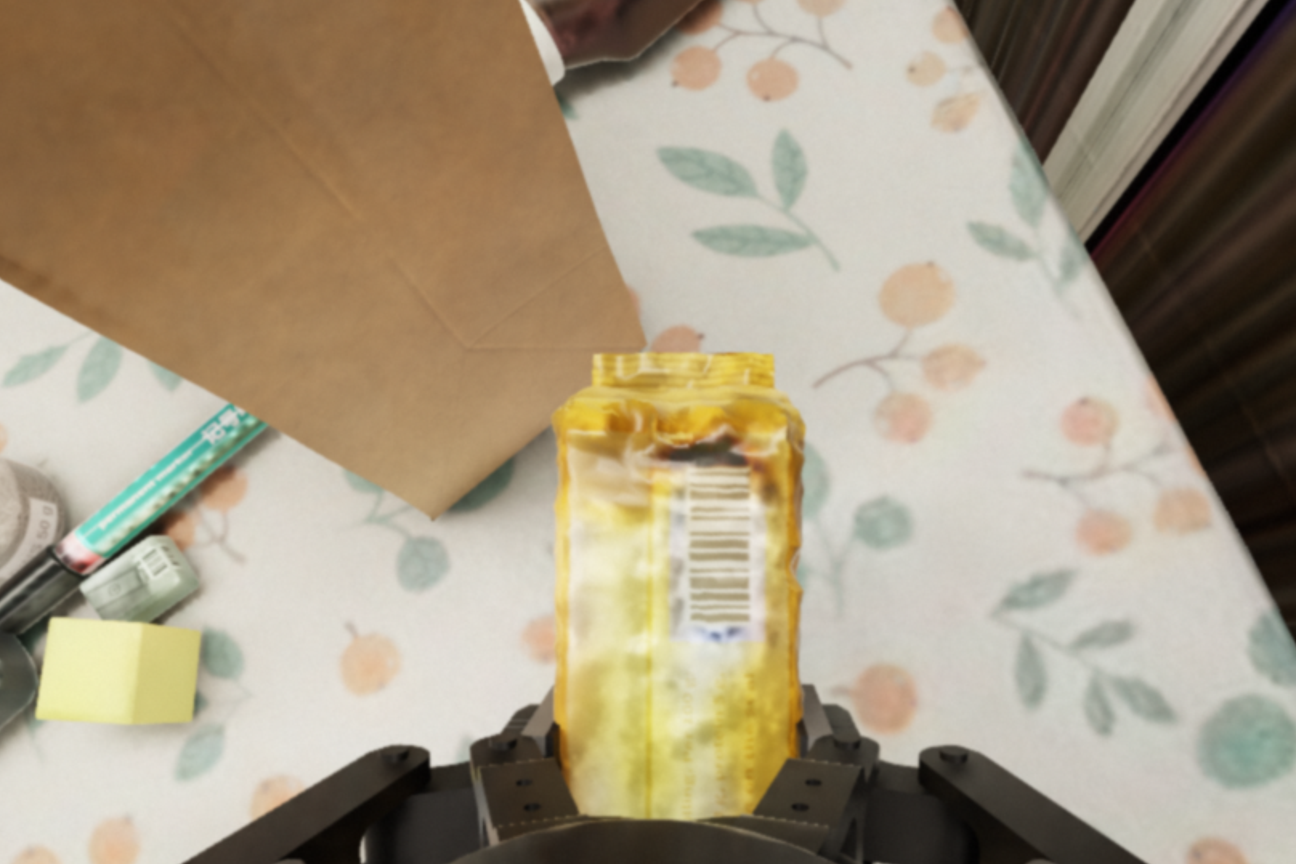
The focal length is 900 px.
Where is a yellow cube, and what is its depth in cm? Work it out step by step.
Position in the image: (79, 662)
Endpoints: (114, 722), (121, 622)
Size in pixels = √((121 - 114)² + (722 - 622)²) = 100 px
Actual size ≈ 3.4 cm
Depth = focal length · actual size / size in pixels = 900 · 3.4 / 100 = 30.6 cm
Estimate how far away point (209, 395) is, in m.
0.36
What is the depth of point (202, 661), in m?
0.34
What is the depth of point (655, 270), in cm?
36.0
